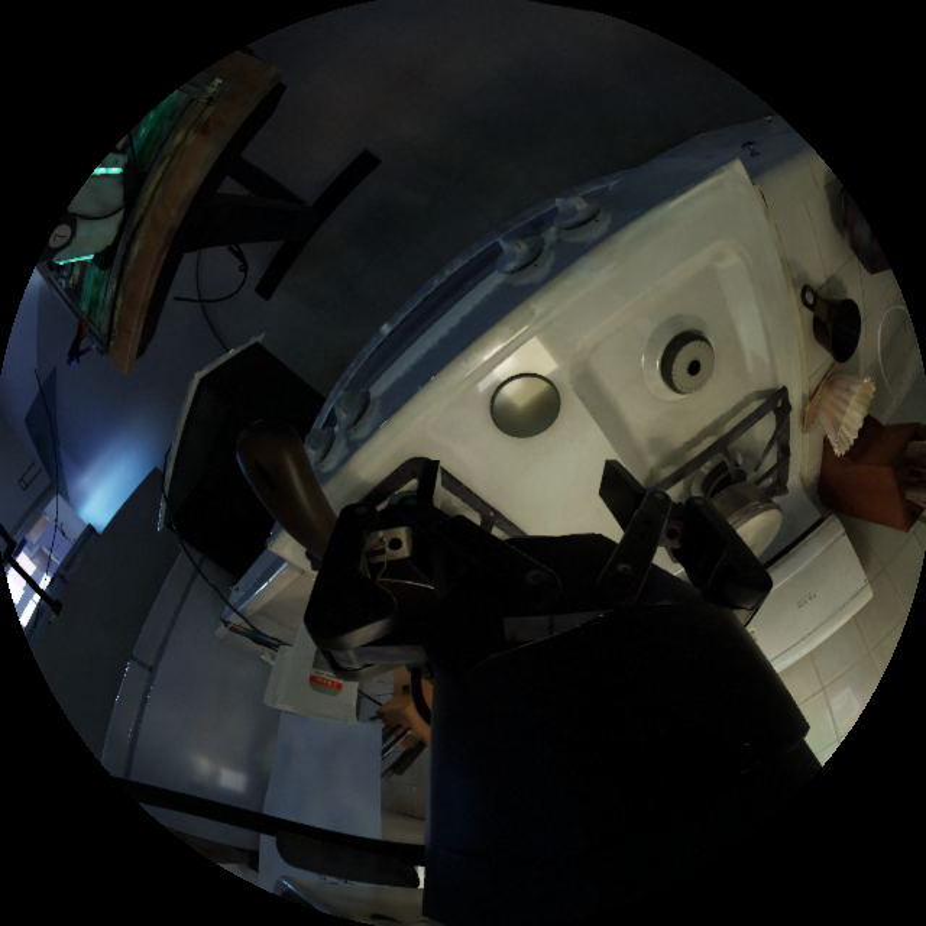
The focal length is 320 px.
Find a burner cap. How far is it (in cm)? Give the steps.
Pixel: (528, 395)
Edges: (500, 430), (550, 380)
Span in pixels = sqrt((550 - 500)^2 + (430 - 380)^2) = 71 px
True span ≈ 6.5 cm
Distance = focal length * true span / span in pixels = 320 * 6.5 / 71 = 29.3 cm
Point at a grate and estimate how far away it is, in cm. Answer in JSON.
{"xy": [783, 421], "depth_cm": 26.6}
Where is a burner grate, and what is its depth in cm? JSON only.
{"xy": [491, 515], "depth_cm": 36.7}
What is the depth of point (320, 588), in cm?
7.6
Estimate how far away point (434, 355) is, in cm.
29.3
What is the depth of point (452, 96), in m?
0.567
